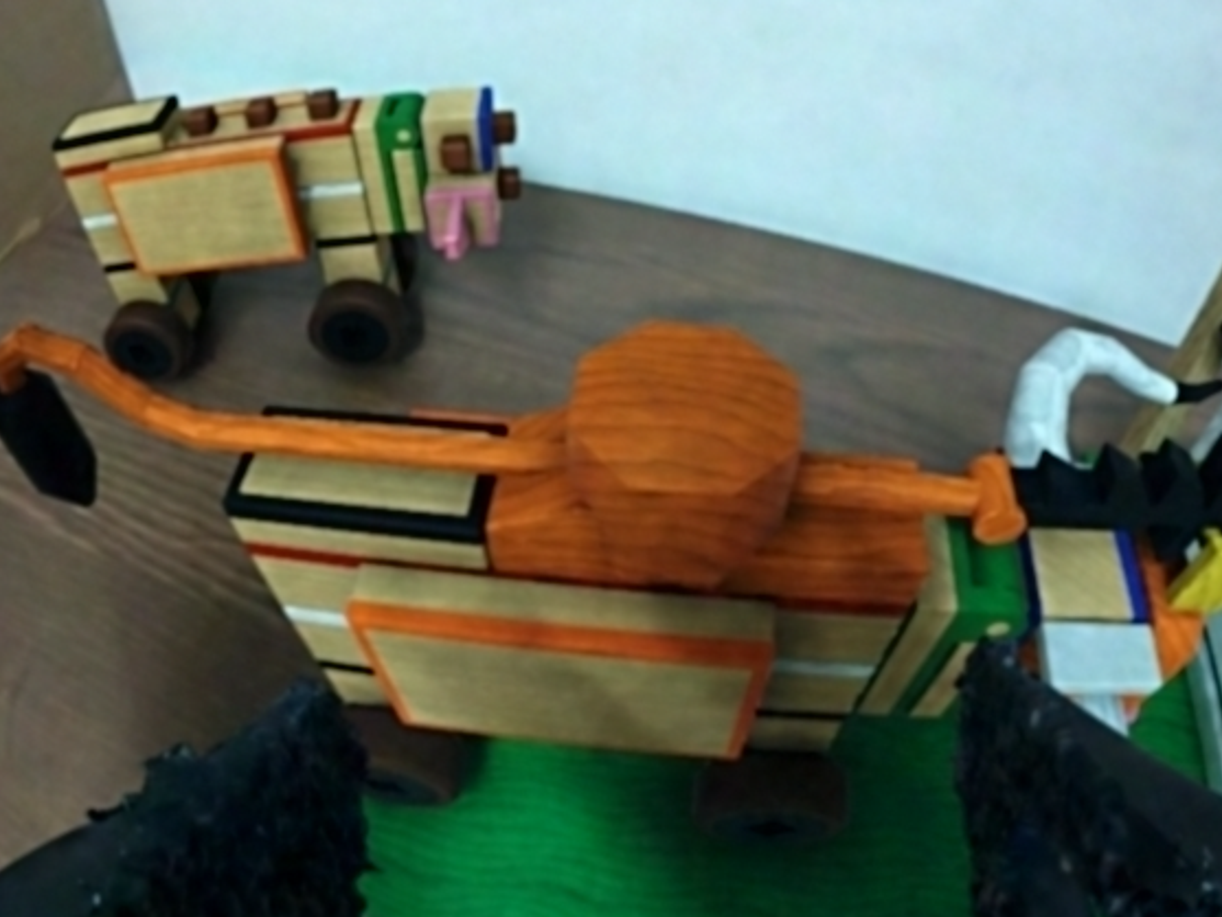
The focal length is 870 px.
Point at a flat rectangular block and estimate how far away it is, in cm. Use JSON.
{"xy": [512, 672], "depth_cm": 19.5}
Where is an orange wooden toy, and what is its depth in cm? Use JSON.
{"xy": [626, 503], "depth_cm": 15.6}
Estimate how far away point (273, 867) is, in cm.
7.2
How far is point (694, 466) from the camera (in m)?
0.15
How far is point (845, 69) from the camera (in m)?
0.44
